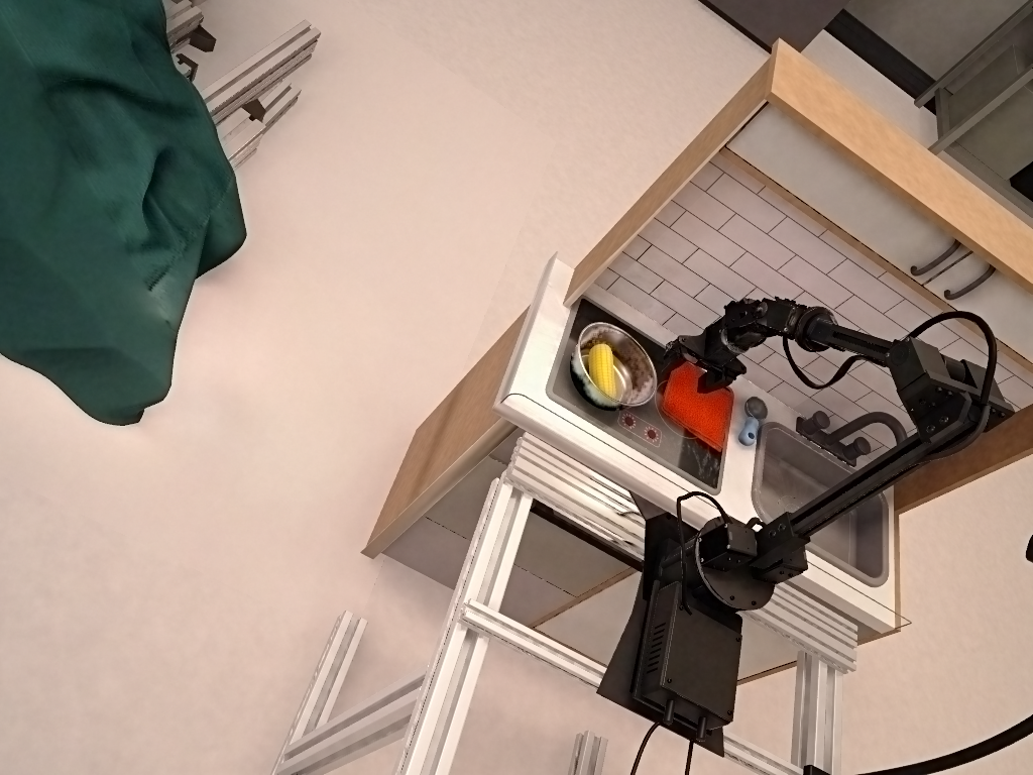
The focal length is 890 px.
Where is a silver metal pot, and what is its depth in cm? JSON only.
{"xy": [627, 381], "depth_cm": 118.0}
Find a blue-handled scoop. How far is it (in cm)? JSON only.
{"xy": [752, 411], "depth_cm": 128.8}
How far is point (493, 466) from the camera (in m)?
1.184
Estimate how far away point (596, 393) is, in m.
1.098
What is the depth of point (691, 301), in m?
1.236
